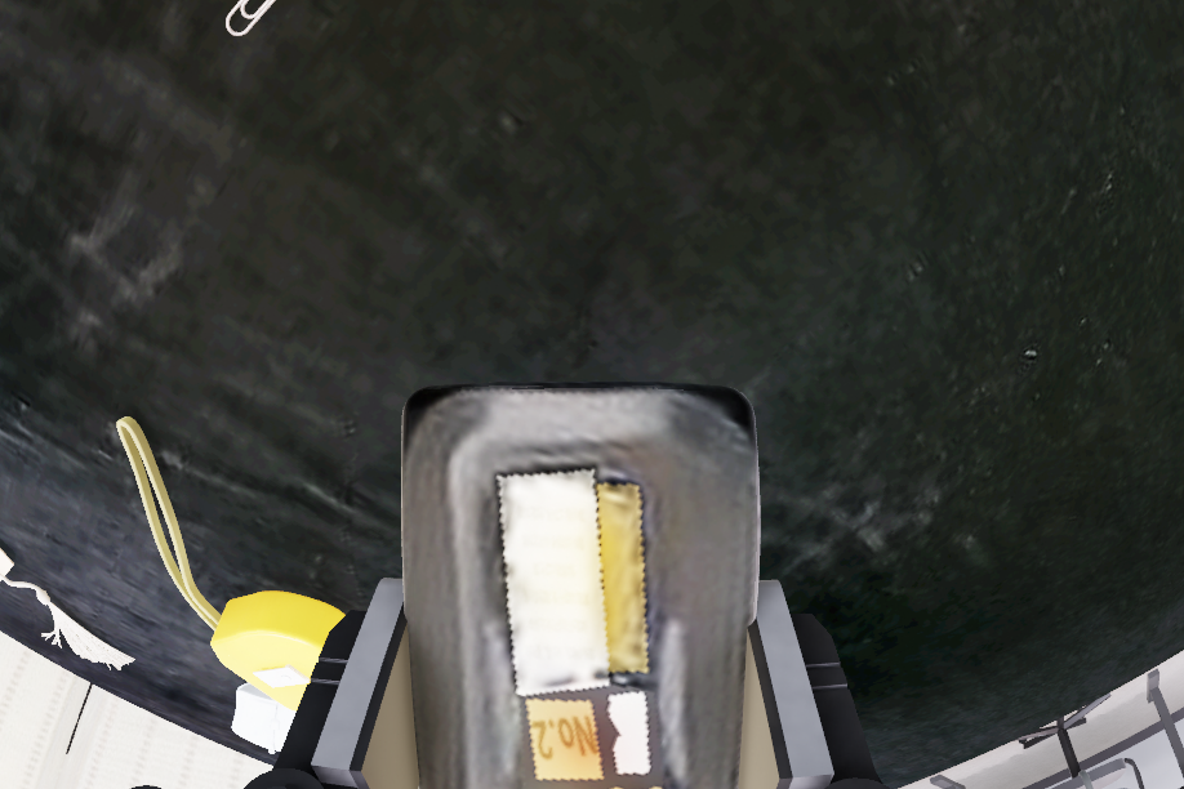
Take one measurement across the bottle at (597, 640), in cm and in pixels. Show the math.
Actual size ≈ 4.7 cm
Edge pixels: (408, 640), (746, 640)
Size in pixels = 746 - 408 = 338 px
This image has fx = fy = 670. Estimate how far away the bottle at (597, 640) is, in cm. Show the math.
Depth = focal length * actual size / size in pixels = 670 * 4.7 / 338 = 9.3 cm
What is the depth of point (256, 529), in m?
0.261
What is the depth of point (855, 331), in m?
0.207
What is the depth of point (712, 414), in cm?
8.6
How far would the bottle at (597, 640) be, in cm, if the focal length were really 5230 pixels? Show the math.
Depth = focal length * actual size / size in pixels = 5230 * 4.7 / 338 = 72.7 cm
